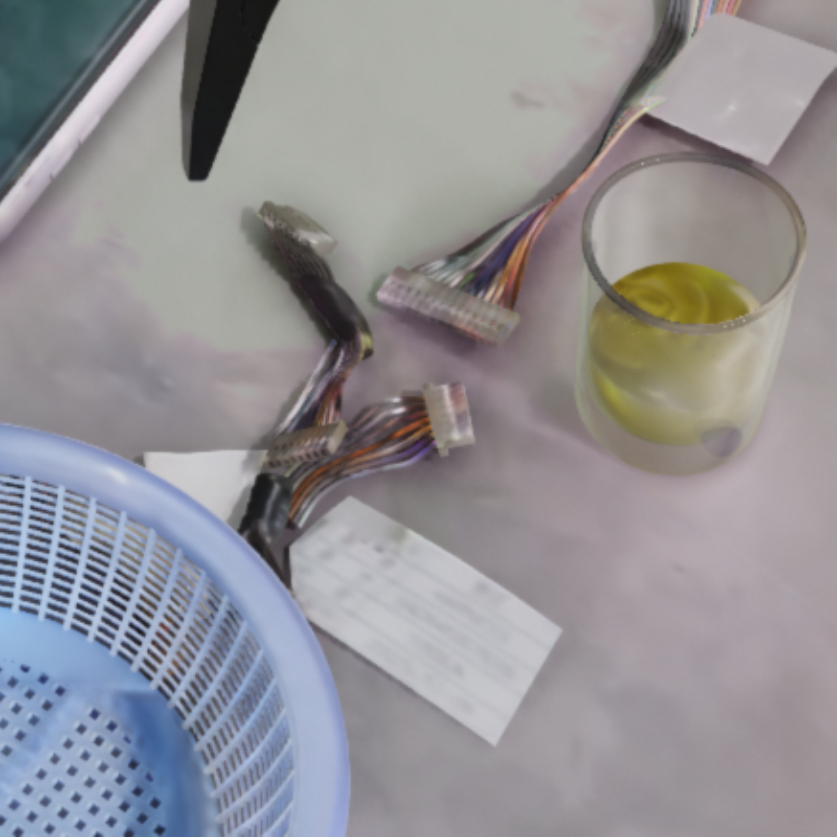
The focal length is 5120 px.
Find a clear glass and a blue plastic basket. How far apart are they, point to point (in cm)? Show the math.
Clear glass: at (703, 234), depth ≈ 130.1 cm
Blue plastic basket: at (138, 498), depth ≈ 123.9 cm
Offset in the image plane ≈ 15.8 cm
Depth offset = 130.1 − 123.9 = 6.2 cm
Straight-line distance = √(offset in the image plane² + depth offset²) = √(15.8² + 6.2²) = 17.0 cm
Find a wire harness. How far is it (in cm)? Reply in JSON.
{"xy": [318, 424], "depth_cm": 129.2}
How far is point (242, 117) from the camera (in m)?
1.370
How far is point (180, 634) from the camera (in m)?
1.245
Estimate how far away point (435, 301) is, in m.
1.326
